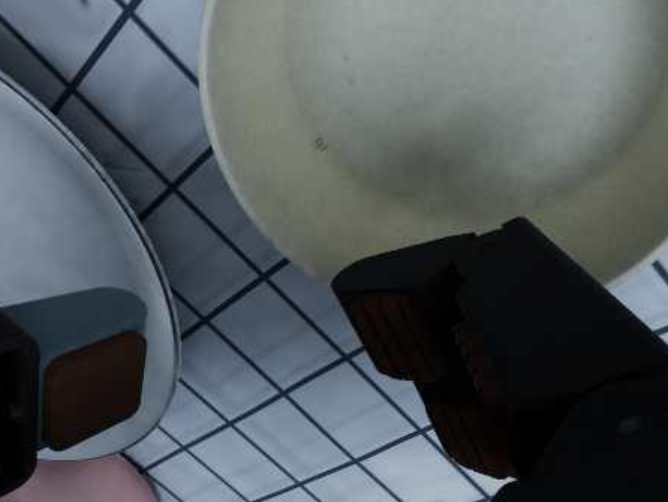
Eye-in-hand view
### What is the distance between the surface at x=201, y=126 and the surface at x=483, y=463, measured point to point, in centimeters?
about 14 centimeters

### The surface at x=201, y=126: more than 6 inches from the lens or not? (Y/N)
Y

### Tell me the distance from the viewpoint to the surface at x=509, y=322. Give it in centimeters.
about 8 centimeters

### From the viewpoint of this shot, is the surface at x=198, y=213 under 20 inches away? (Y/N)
Y

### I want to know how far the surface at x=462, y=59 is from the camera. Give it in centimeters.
about 18 centimeters

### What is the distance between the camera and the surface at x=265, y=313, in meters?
about 0.26 meters

